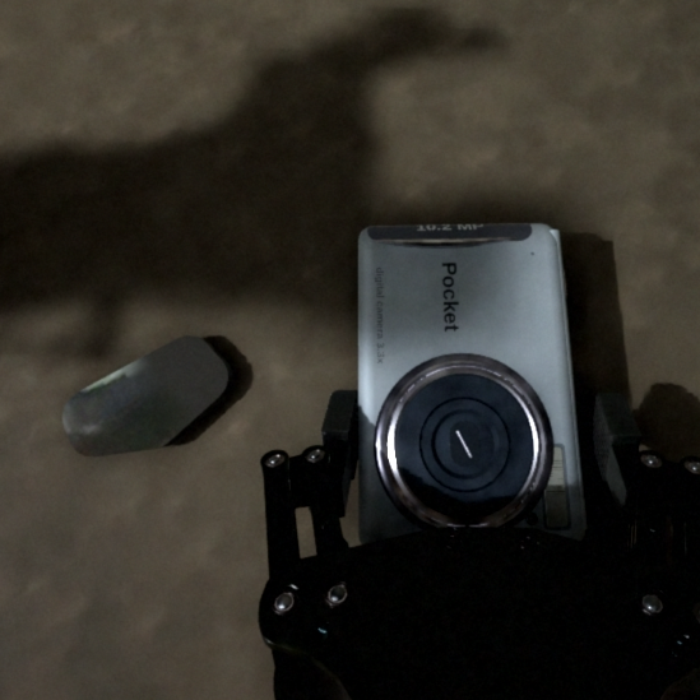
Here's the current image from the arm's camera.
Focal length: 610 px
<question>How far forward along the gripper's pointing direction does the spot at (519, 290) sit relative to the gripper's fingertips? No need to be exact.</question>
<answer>approx. 0.02 metres</answer>
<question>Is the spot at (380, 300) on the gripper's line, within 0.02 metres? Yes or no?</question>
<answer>no</answer>
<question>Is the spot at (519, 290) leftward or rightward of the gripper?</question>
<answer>right</answer>
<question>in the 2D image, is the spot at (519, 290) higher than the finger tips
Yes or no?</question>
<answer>yes</answer>
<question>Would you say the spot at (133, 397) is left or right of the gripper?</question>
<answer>left</answer>
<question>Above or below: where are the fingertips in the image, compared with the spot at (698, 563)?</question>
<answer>above</answer>
